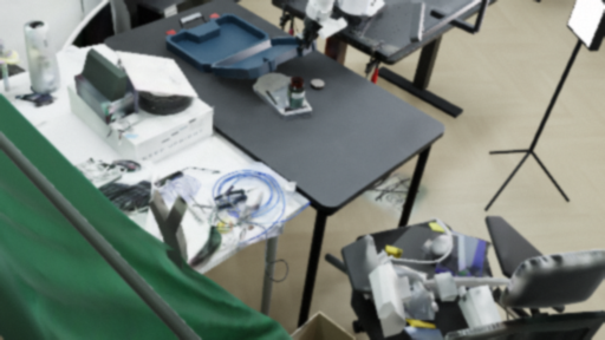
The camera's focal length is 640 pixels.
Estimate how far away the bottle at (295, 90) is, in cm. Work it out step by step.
True size ≈ 12.2 cm
Edge pixels: (293, 109), (297, 76)
Apparent size = √((297 - 293)² + (109 - 76)²) = 33 px
Distance = focal length · true size / apparent size = 640 · 12.2 / 33 = 236.6 cm
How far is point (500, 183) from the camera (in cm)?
336.3
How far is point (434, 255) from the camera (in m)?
2.194
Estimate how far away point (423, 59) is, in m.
3.779
